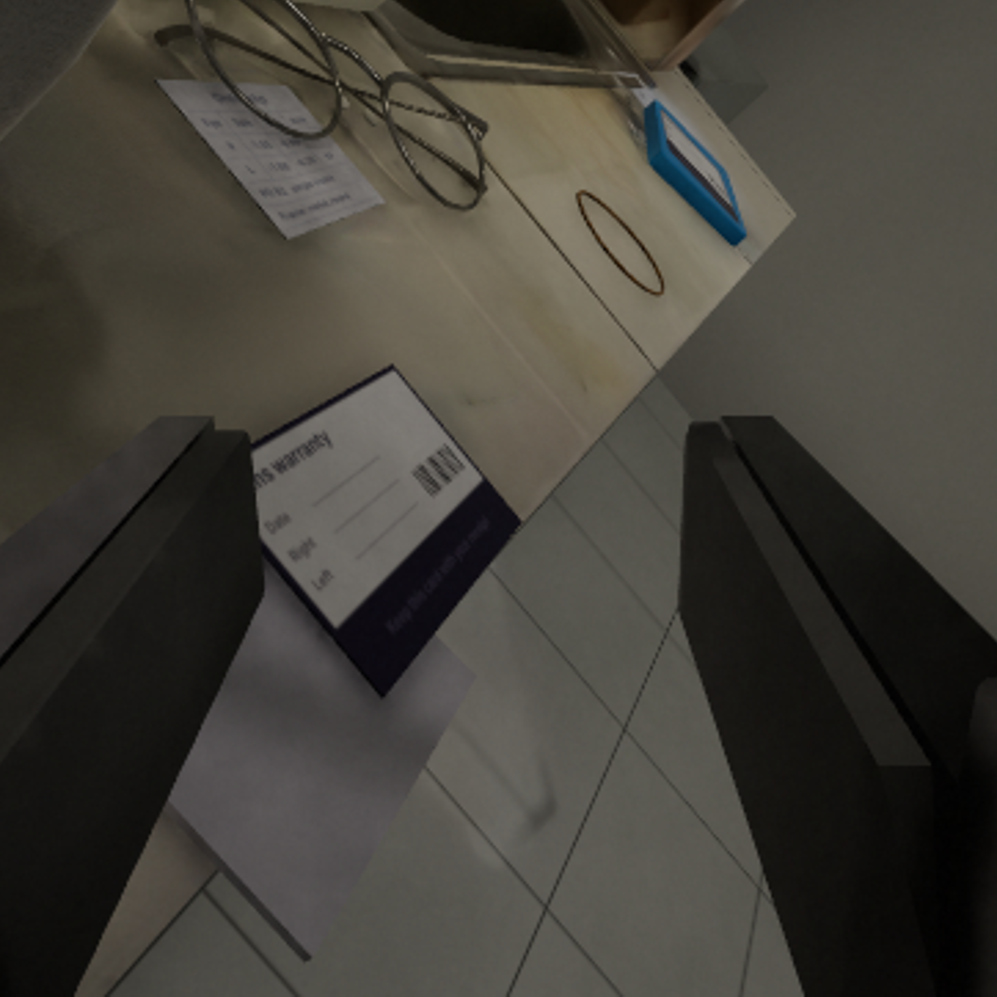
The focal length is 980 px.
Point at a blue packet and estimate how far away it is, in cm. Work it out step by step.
Pixel: (692, 166)
Opposite edges: (644, 124), (743, 222)
Size in the image = sqrt((743 - 644)^2 + (222 - 124)^2) = 139 px
True size ≈ 9.8 cm
Distance = focal length * true size / size in the image = 980 * 9.8 / 139 = 69.1 cm
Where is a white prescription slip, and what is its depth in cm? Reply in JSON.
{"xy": [298, 191], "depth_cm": 28.8}
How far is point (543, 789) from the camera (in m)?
1.60
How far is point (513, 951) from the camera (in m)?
1.36
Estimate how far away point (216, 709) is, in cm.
16.5
